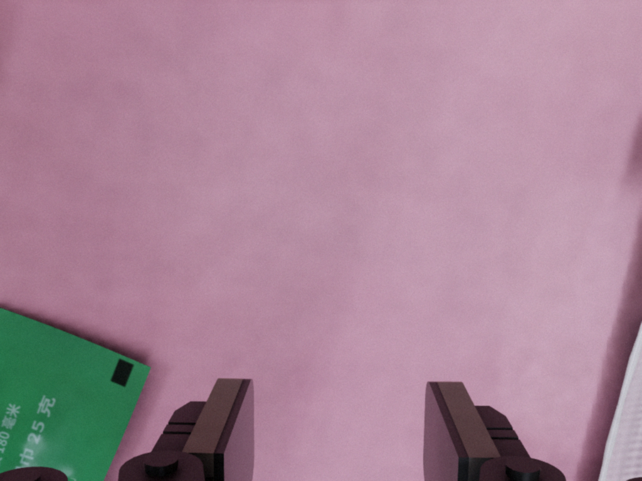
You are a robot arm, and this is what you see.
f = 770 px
Query: Need depth of the point at (472, 246) from the camera. (in cm) Round it.
Result: 24 cm
Query: How far is the point at (178, 160) from where the picture was taken? (in cm) Round it.
Result: 23 cm
Query: Range to the point at (432, 188)? (in cm) Round it.
Result: 24 cm
Query: Is the camera more than 30 cm away from the point at (215, 185)?
Result: Nope
